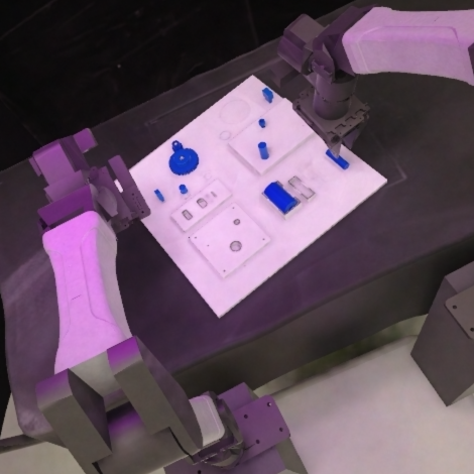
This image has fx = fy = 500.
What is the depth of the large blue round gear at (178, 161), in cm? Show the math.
Actual size: about 6.4 cm
Endpoints: (168, 161), (198, 161)
Size in the image = 198 - 168 = 30 px
Depth = focal length * actual size / size in the image = 500 * 6.4 / 30 = 106.7 cm
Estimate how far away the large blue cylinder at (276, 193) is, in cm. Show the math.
Actual size: about 6.1 cm
Endpoints: (268, 185), (291, 208)
Size in the image = sqrt((291 - 268)^2 + (208 - 185)^2) = 33 px
Depth = focal length * actual size / size in the image = 500 * 6.1 / 33 = 92.4 cm
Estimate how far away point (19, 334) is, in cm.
94.6
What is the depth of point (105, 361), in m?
0.403
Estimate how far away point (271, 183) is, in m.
0.901
